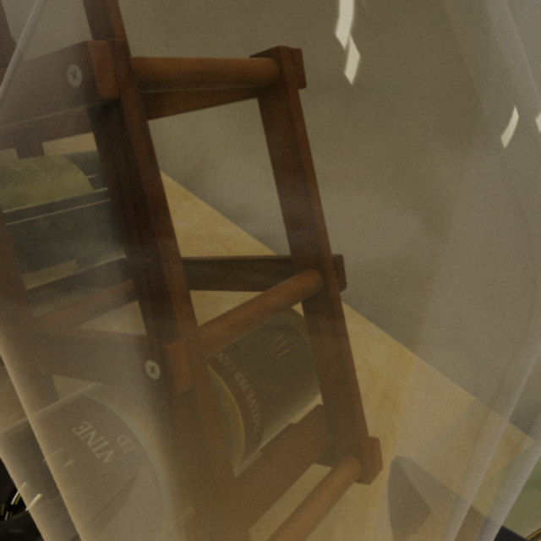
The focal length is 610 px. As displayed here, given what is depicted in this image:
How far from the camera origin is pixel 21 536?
3.40 inches

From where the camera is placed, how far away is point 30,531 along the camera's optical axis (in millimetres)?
88

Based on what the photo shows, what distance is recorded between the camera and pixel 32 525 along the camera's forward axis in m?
0.09

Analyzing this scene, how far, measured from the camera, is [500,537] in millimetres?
91

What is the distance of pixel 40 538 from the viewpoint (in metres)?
0.09

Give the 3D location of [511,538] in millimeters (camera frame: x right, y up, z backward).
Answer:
(36, -40, -91)

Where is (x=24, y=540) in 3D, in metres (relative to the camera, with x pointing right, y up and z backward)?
(-0.034, -0.038, -0.085)

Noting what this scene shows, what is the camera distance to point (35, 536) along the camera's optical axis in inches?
3.41

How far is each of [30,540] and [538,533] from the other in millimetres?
341

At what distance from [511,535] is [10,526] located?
0.07 meters

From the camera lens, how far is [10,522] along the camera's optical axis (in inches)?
3.59

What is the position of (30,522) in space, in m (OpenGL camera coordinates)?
(-0.036, -0.038, -0.092)

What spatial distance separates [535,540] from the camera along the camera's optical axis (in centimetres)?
35.5

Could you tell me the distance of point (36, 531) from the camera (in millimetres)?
88
